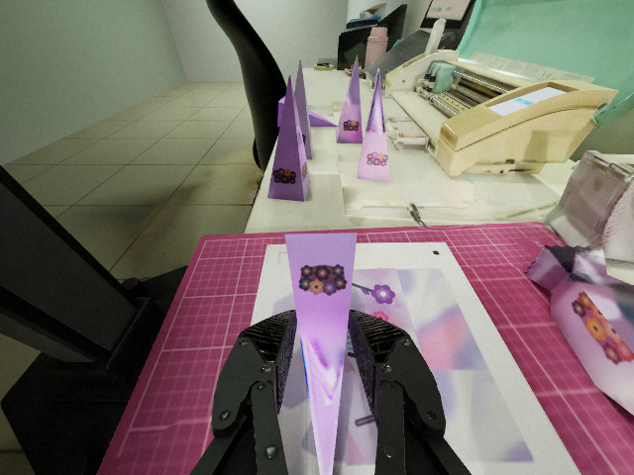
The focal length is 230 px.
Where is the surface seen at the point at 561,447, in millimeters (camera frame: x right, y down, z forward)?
(152, 131, 142)

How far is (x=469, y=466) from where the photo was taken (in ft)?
0.446

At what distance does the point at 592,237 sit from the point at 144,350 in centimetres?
87.5

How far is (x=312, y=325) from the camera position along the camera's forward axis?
0.149 metres

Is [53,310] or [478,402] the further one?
[53,310]

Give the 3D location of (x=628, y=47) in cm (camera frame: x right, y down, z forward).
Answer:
(45.8, -28.0, 33.4)

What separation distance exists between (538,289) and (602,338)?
7.1 centimetres

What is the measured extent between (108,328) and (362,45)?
153.1 cm

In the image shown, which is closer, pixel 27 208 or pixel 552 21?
pixel 27 208

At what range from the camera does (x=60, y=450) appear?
473mm

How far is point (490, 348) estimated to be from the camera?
0.184m

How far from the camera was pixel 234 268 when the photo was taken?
0.248 metres

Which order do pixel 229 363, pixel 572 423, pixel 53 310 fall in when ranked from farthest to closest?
pixel 53 310, pixel 572 423, pixel 229 363

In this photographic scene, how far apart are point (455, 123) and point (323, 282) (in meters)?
0.384

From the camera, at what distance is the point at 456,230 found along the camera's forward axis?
0.295m

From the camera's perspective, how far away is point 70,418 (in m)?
0.512

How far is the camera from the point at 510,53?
0.533 metres
